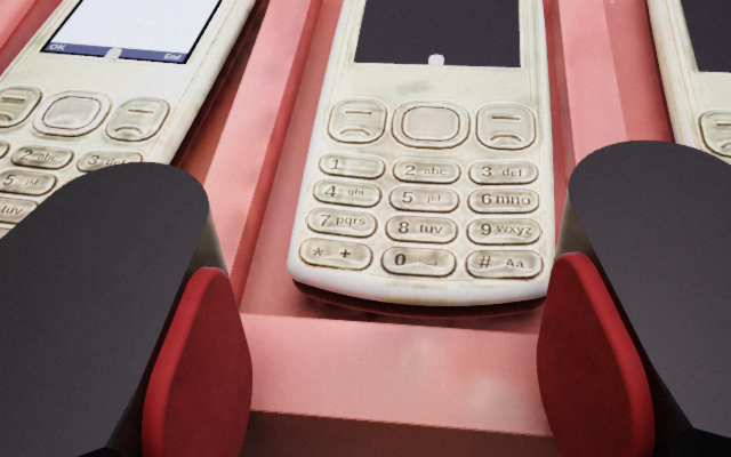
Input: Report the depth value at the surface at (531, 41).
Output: 0.18 metres
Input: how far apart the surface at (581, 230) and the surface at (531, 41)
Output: 0.10 metres
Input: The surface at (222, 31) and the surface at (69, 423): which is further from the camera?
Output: The surface at (222, 31)
